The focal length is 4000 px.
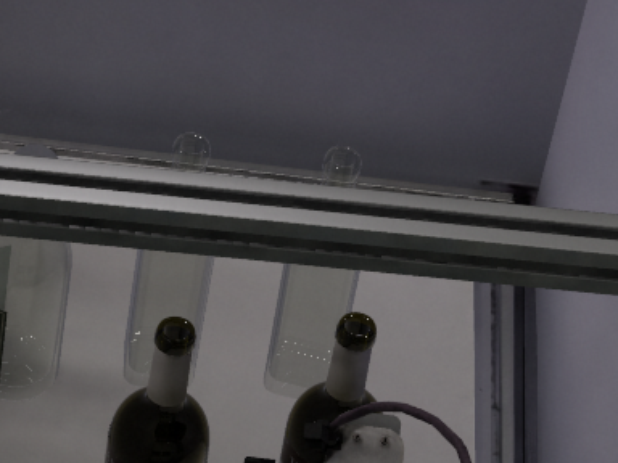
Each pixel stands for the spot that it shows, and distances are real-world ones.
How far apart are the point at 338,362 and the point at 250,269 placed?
17.05 inches

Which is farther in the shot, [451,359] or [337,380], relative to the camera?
[451,359]

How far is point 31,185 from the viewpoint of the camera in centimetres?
198.4

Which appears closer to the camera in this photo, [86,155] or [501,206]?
[501,206]

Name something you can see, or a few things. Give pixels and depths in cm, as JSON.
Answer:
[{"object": "clear bottle", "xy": [26, 360], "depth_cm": 317.3}, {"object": "dark wine bottle", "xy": [177, 450], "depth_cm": 293.4}]

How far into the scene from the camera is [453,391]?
328.1cm

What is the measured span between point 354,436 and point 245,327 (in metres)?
0.51

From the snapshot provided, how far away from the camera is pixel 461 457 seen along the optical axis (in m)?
2.65

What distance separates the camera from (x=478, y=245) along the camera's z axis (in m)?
2.00

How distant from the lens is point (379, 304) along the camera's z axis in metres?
3.34

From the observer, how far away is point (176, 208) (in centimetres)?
198.6

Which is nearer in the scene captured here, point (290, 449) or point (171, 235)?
point (171, 235)

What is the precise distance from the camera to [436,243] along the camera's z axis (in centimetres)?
199.9

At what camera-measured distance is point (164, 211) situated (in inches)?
78.15

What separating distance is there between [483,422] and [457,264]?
1284 millimetres

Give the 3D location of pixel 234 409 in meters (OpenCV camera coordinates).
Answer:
(-0.061, 0.144, 3.236)

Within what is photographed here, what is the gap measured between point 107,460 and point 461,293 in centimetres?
49.2

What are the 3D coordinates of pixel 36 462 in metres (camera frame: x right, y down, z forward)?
(-0.216, 0.183, 3.169)
